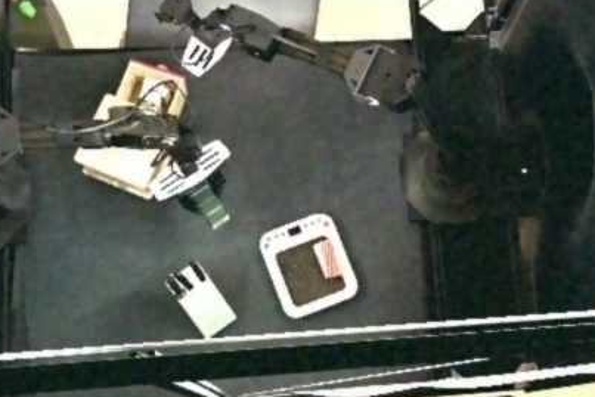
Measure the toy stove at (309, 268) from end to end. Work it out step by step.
Physical size ≈ 18.3 cm
Opposite edges: (292, 223), (324, 307)
Size in pixels = √((324 − 292)² + (307 − 223)²) = 90 px
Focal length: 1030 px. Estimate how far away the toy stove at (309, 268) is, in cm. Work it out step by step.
Distance from the camera = focal length × physical size / size in pixels = 1030 × 18.3 / 90 = 209.4 cm
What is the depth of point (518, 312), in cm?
209.2
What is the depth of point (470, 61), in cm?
222.2
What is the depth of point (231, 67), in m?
2.172
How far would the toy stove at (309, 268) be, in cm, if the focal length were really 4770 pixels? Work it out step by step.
Distance from the camera = focal length × physical size / size in pixels = 4770 × 18.3 / 90 = 969.9 cm
